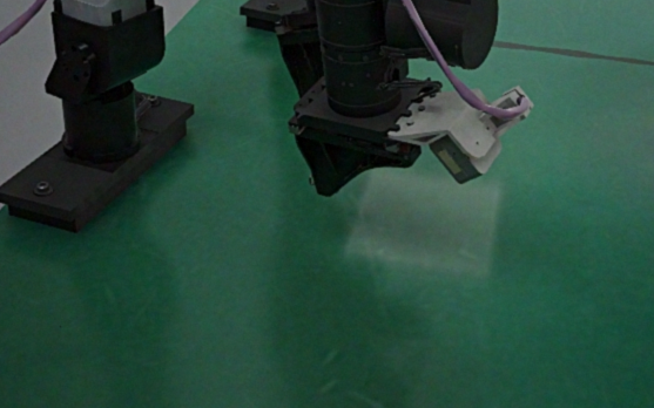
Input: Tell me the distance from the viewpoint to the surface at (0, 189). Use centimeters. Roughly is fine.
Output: ~84 centimeters
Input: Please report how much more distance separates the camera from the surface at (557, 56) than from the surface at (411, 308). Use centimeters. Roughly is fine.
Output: ~42 centimeters
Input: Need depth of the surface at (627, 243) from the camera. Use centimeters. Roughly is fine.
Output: ~86 centimeters
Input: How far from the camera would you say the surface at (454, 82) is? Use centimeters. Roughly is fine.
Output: ~59 centimeters
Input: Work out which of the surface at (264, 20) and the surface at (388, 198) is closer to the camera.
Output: The surface at (388, 198)
